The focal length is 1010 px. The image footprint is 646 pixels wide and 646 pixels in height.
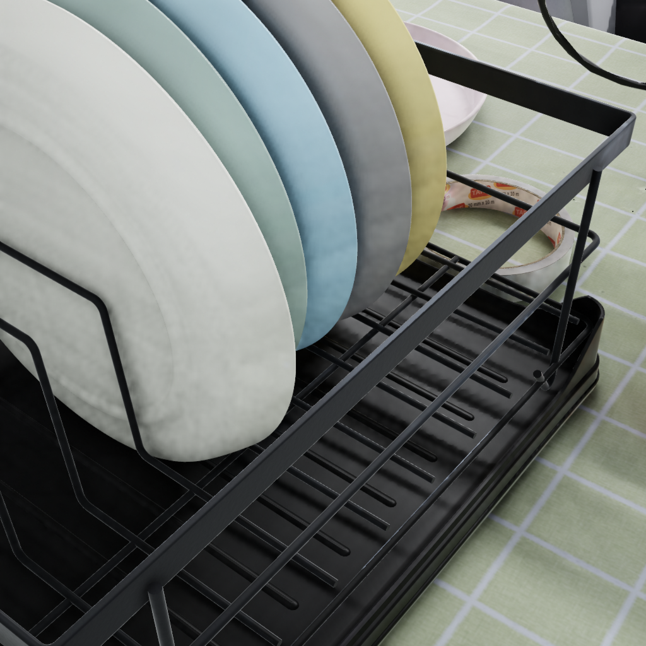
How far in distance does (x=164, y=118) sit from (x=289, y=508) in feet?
0.55

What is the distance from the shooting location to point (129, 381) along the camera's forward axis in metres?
0.35

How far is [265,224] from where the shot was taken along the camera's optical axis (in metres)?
0.32

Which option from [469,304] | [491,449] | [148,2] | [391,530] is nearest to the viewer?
[148,2]

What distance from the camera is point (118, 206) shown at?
292mm

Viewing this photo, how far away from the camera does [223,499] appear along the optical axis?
24.3 cm

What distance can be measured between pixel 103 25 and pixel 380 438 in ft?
0.64

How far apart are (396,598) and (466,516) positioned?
0.150 ft

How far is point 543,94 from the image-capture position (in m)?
0.40

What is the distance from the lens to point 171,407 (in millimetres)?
342

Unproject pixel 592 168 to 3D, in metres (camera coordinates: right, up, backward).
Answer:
(0.097, 0.056, -0.364)

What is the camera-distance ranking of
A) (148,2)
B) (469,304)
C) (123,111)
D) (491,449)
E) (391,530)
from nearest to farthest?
(123,111)
(148,2)
(391,530)
(491,449)
(469,304)

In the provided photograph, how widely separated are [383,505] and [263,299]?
12.5 centimetres

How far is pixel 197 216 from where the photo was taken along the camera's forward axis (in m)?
0.28

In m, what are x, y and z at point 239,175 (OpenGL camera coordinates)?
(-0.026, 0.046, -0.313)

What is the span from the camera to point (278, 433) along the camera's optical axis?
1.360 feet

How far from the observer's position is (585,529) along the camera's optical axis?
1.296ft

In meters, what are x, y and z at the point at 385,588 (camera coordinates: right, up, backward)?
(0.022, -0.094, -0.358)

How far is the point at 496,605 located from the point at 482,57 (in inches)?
17.79

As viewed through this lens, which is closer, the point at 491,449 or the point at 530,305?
the point at 530,305

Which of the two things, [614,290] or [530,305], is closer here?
[530,305]

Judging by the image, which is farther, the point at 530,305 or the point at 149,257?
the point at 530,305

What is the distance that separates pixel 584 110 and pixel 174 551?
251 millimetres
